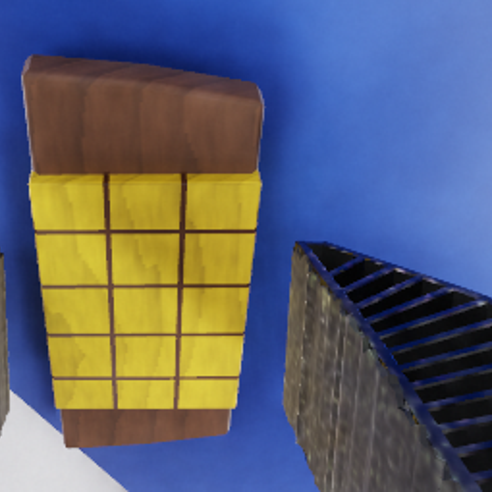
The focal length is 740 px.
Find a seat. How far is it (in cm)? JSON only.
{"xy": [141, 182], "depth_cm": 9.5}
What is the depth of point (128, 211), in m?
0.097
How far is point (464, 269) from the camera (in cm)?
11.7
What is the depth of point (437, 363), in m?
0.069
